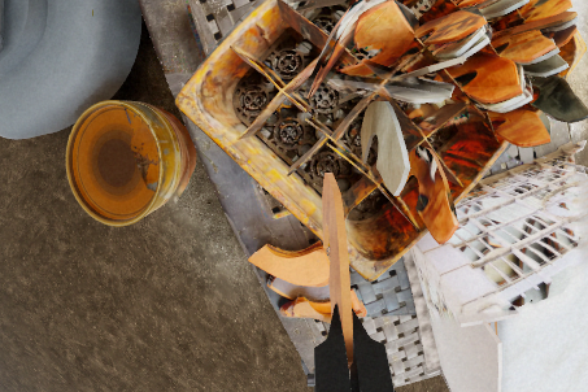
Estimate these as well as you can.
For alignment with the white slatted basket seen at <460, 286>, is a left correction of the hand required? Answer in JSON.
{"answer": false}
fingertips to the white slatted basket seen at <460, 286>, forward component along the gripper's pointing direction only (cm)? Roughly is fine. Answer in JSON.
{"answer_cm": 6}
